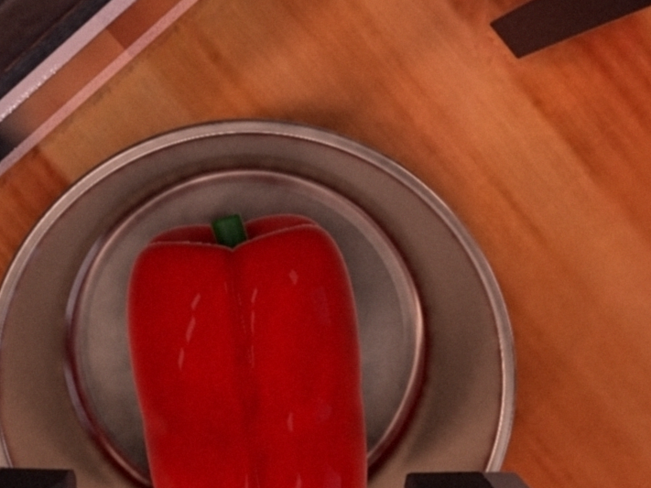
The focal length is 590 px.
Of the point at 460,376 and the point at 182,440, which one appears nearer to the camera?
the point at 182,440

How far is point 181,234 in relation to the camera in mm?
120

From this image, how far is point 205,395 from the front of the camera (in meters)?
0.10

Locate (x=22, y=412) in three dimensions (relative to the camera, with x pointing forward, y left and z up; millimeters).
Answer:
(115, 62, -34)

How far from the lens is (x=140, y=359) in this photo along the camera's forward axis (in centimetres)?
10.3

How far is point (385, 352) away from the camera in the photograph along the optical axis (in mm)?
148

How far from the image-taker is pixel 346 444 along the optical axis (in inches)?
4.29

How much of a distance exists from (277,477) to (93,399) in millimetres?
59

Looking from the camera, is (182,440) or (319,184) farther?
(319,184)

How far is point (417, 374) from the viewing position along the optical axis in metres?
0.15

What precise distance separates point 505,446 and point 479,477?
0.127ft

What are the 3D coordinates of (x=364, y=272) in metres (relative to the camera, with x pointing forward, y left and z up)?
(0.145, -0.009, -0.007)

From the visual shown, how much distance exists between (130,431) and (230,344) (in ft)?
0.20

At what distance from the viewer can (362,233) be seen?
0.14m

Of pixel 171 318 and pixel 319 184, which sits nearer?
pixel 171 318

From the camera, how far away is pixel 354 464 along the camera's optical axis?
0.11m

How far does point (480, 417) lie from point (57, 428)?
90 mm
